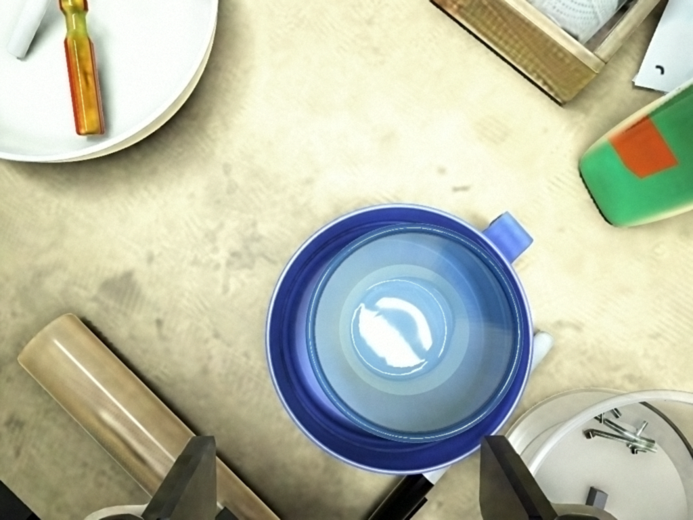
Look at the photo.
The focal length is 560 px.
Compute the depth of the light blue container at pixel (x=387, y=300) in camera coordinates. (Unit: centimeters)
approx. 26.4 cm

Less than 20 cm from the camera: is that where the white pen at pixel (x=15, y=47) is?
no

How far away from the viewer does the shiny metal rods at pixel (x=643, y=441) sit in centimeters?
approx. 25.8 cm

the camera and the hammer at pixel (x=99, y=386) less than 60 cm apart?
yes

i need the depth for pixel (x=623, y=141)
(Unit: centimeters)
approx. 24.4 cm

How far away does pixel (x=351, y=84) sit from the point where this was shot in centimeters?
approx. 28.3 cm

Now find how far the white pen at pixel (x=15, y=47) is from the light blue container at pixel (x=387, y=300). (Unit: centimeters)
approx. 21.3 cm

